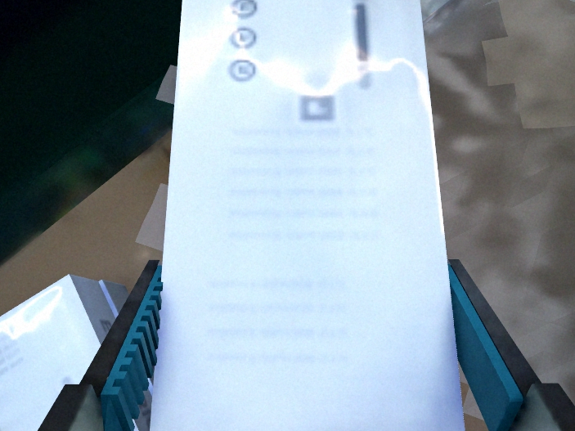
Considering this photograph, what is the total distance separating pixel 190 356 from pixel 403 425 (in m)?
0.06

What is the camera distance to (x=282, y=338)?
0.12 m

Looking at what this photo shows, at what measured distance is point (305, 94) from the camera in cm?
13.7

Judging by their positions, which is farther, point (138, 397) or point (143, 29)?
point (143, 29)

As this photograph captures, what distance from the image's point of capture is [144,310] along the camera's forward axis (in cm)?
11.1

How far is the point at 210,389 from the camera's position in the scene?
0.372 ft

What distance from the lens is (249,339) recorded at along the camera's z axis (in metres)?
0.12

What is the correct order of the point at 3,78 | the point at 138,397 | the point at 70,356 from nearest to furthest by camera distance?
the point at 138,397, the point at 70,356, the point at 3,78

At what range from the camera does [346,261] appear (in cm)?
12.2

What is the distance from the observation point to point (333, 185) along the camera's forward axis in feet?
0.42

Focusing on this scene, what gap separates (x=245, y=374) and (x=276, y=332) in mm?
15

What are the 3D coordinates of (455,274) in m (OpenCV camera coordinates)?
(0.053, 0.018, 0.124)

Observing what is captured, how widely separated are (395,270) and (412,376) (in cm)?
3.1

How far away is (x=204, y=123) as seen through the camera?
0.13 m

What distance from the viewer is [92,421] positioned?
0.09 metres

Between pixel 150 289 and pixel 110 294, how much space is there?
5.58 inches

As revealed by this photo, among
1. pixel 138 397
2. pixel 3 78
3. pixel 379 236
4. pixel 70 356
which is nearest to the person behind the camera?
pixel 138 397

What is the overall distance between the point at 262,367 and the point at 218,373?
0.01 metres

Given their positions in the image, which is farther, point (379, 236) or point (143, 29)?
point (143, 29)

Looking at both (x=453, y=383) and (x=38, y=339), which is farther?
(x=38, y=339)

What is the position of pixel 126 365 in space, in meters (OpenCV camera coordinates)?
(-0.039, 0.036, 0.096)

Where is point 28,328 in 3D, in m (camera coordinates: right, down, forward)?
(-0.136, 0.059, 0.208)

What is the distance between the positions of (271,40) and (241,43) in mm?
11
